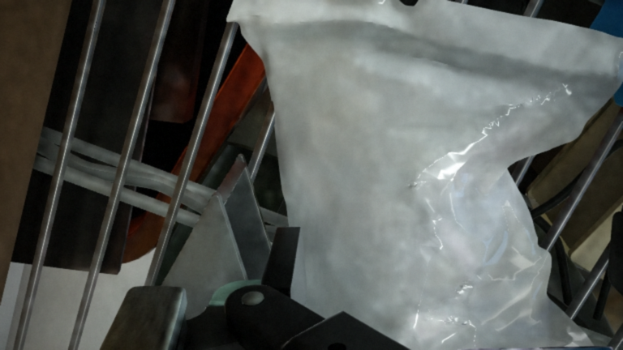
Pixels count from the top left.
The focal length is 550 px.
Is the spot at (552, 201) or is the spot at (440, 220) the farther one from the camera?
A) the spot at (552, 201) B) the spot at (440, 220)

A) the spot at (552, 201)

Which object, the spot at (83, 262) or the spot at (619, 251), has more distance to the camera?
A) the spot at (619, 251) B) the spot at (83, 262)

B) the spot at (83, 262)

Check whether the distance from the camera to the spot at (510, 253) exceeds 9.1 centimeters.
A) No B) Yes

B) Yes

